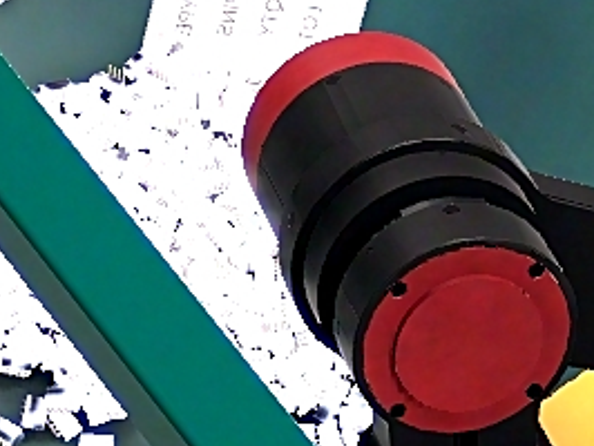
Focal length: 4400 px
The tiny connector at 12,360 is how far from the spot at 523,364? 444 mm
In this picture, how far from the camera is the spot at 523,402? 959 mm
What depth does the camera see the tiny connector at 12,360 at? 1373 mm
Is the spot at 92,324 farther from the camera than the spot at 260,308, or is it the other way around? the spot at 260,308
Do you think the spot at 253,306 or the spot at 530,404 is closer to the camera? the spot at 530,404
Please determine how far apart the spot at 543,215 and the spot at 253,306 are. 403 mm
Using depth, how far is the spot at 260,308 from the spot at 92,324? 517 mm
How far back from the lens is the spot at 543,215? 981 mm
